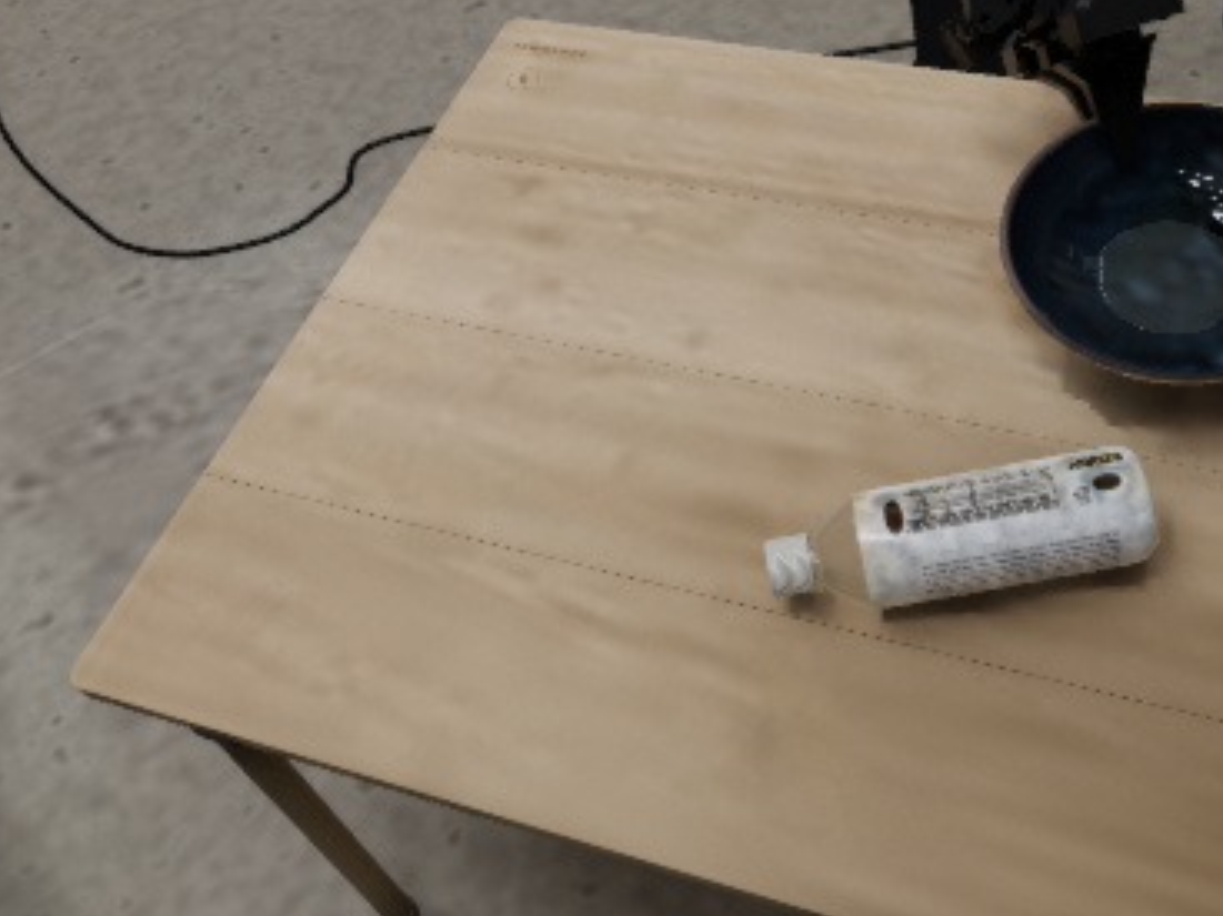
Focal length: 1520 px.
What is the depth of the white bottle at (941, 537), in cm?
80.3
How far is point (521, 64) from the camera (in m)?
1.177
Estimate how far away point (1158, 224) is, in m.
0.934
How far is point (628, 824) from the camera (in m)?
0.790
